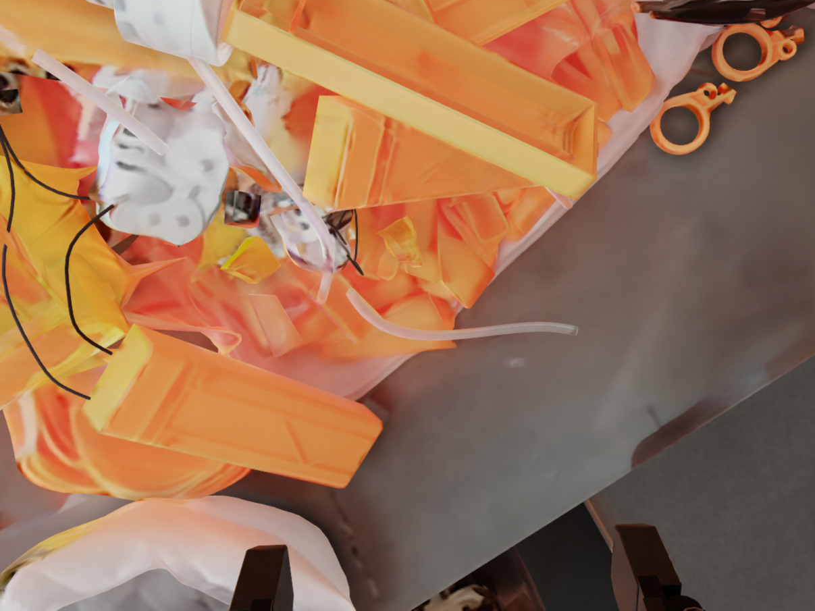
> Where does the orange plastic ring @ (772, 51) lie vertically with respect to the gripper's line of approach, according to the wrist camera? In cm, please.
Up by 7.9cm.
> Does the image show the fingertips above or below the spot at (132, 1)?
Below.
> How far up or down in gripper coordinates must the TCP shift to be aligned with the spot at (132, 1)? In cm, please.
Up by 10.9cm.
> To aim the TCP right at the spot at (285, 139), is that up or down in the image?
Up.
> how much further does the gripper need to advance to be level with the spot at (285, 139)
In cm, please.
15.0cm.
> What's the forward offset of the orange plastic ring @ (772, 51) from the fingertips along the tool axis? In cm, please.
20.5cm.
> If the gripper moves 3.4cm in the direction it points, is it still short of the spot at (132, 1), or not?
Yes.
